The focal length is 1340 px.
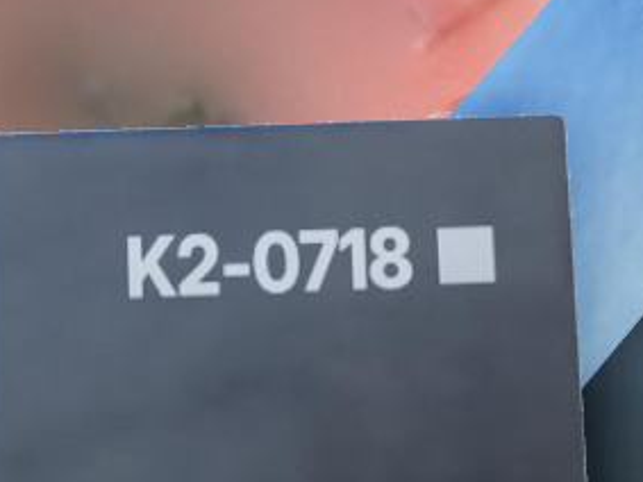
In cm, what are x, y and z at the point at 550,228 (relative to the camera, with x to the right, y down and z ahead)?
(1.7, -0.1, 10.1)

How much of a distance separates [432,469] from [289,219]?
0.069 ft

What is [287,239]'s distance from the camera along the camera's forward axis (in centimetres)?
10.0

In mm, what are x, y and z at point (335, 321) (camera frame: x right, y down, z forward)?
(1, 6, 99)

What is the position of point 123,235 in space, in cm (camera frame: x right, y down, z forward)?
(-1.5, 0.0, 9.9)

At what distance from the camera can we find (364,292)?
0.327ft

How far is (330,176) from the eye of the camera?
100mm

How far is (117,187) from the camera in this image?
100 mm

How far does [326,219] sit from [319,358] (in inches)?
0.40

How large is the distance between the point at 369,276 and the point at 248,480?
1.7cm

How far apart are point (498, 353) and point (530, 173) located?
1.4 centimetres

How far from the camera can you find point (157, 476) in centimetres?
9.8

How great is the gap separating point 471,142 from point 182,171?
0.071 feet

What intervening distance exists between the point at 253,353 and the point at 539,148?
0.086 feet

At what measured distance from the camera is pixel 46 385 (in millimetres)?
98

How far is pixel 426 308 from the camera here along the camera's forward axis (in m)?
0.100

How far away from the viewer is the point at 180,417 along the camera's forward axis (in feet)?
0.322

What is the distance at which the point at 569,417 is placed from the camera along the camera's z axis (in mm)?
99
